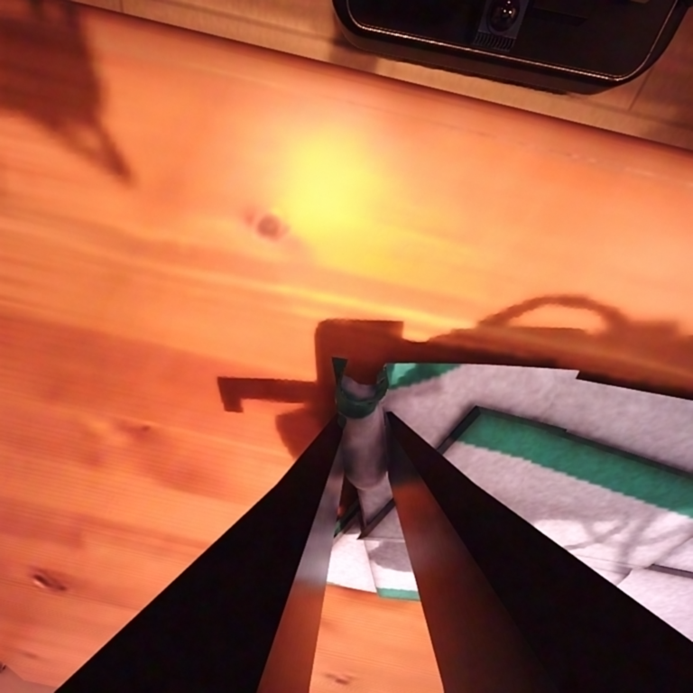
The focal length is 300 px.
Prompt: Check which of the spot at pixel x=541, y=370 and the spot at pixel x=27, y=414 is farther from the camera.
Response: the spot at pixel x=27, y=414

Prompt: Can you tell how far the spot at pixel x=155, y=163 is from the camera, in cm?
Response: about 8.4 cm

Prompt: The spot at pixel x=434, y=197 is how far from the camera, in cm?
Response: about 8.1 cm

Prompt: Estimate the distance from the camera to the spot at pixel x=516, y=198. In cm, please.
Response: about 7.9 cm

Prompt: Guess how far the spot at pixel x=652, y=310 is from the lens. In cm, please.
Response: about 9.0 cm

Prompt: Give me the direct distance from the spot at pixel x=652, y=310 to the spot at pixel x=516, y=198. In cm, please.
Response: about 5.6 cm

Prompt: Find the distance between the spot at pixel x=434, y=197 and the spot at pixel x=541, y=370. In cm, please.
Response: about 6.3 cm

